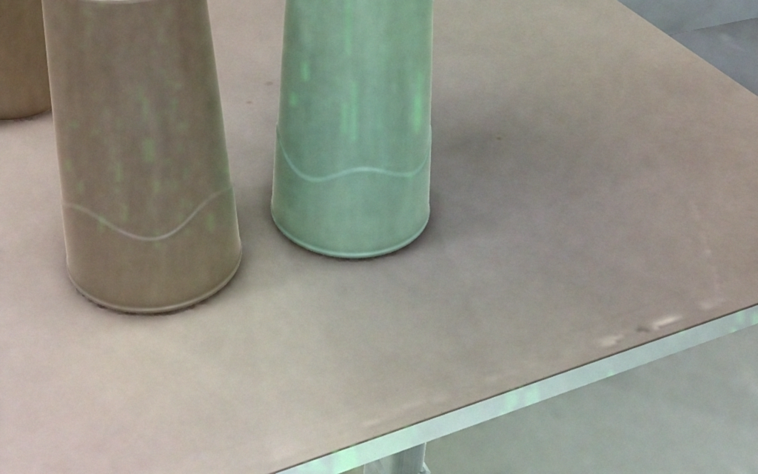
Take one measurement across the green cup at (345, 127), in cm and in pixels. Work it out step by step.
True size: about 8.0 cm
Edge pixels: (276, 126), (431, 130)
Size in pixels = sqrt((431 - 276)^2 + (130 - 126)^2) = 155 px
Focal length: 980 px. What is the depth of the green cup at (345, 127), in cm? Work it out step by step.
Depth = focal length * true size / size in pixels = 980 * 8.0 / 155 = 50.6 cm
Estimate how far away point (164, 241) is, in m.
0.455
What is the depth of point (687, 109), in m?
0.659
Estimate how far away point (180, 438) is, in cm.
42.1
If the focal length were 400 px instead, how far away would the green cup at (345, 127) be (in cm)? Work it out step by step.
Depth = focal length * true size / size in pixels = 400 * 8.0 / 155 = 20.6 cm
